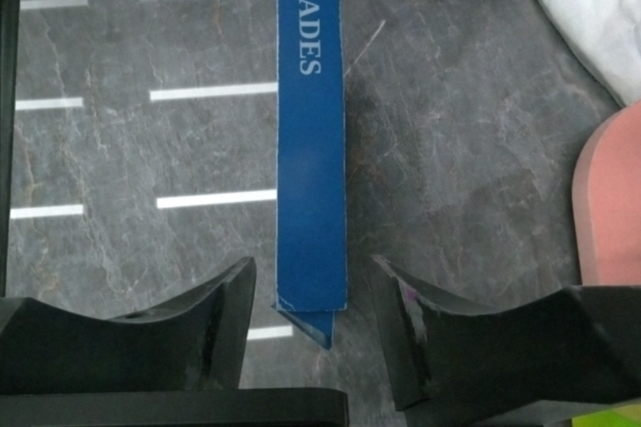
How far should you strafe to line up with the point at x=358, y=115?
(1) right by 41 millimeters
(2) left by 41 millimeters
1
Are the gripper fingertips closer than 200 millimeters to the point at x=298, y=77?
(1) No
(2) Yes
2
